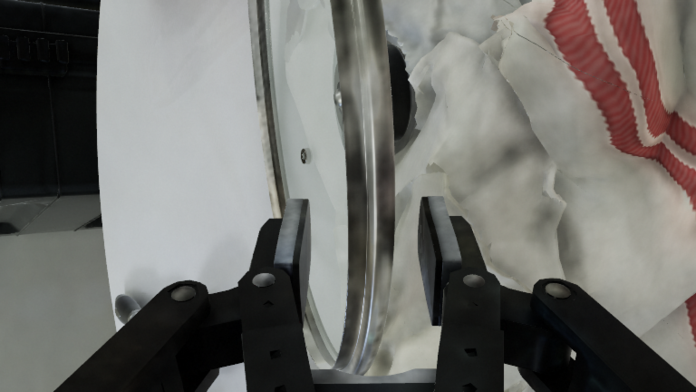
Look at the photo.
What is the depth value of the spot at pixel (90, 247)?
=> 160.3 centimetres
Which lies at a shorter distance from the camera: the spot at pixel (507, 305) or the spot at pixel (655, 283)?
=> The spot at pixel (507, 305)
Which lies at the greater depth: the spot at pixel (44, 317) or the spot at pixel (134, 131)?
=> The spot at pixel (44, 317)
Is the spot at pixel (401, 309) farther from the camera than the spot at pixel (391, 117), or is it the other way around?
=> The spot at pixel (401, 309)
